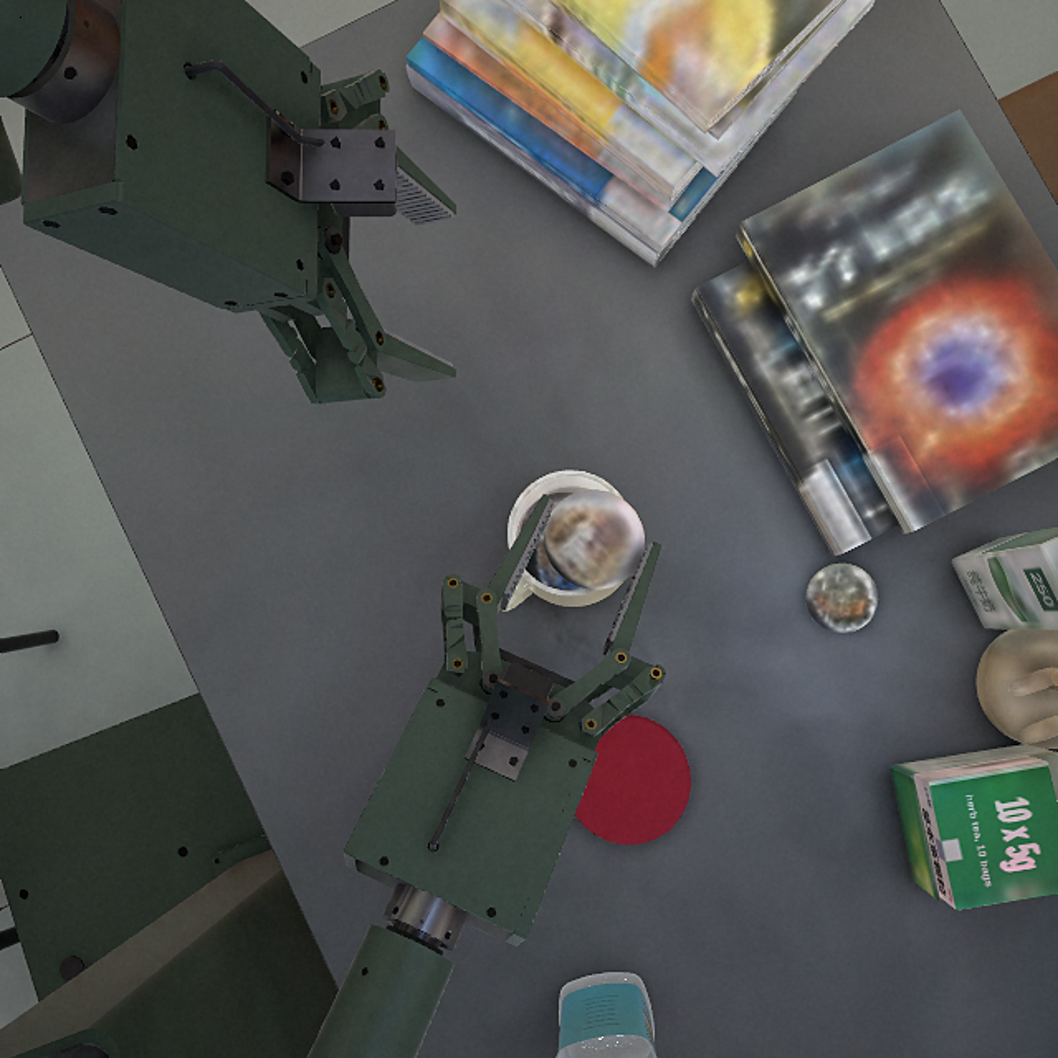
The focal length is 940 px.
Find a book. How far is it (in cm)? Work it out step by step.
Pixel: (910, 230)
Edge pixels: (848, 167), (1021, 476)
Size in the image = √((1021 - 848)² + (476 - 167)²) = 354 px
Physical size ≈ 23.6 cm
Distance = focal length · physical size / size in the image = 940 · 23.6 / 354 = 62.7 cm
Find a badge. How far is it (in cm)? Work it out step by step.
Pixel: (592, 528)
Edge pixels: (576, 584), (612, 494)
Size in the image = √((612 - 576)² + (584 - 494)²) = 97 px
Physical size ≈ 5.9 cm
Distance = focal length · physical size / size in the image = 940 · 5.9 / 97 = 57.2 cm
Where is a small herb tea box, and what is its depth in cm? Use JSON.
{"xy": [976, 820], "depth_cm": 57.2}
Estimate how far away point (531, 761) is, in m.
0.462
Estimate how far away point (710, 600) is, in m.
0.669
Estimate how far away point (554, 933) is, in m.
0.654
